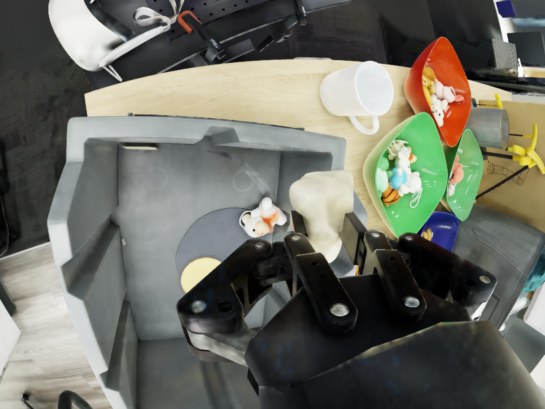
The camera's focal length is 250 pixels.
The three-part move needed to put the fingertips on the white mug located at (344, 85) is 2.6 inches right, 4.5 inches up and 7.4 inches forward.
